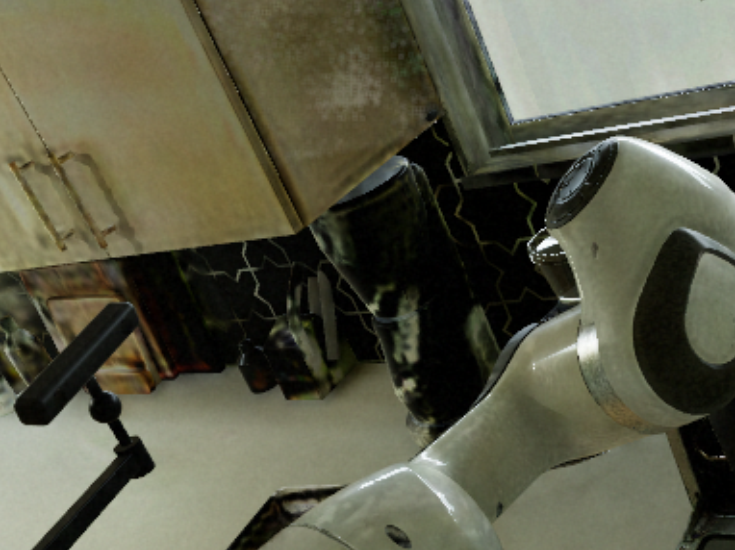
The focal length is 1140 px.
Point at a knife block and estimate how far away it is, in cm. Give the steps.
Location: (316, 362)
Opposite edges: (263, 346), (334, 321)
Apparent size = sqrt((334 - 263)^2 + (346 - 321)^2) = 75 px
Real size: about 13.9 cm
Distance from the camera = focal length * real size / apparent size = 1140 * 13.9 / 75 = 211.3 cm
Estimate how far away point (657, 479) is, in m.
1.464
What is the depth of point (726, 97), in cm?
150.4
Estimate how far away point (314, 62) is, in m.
1.459
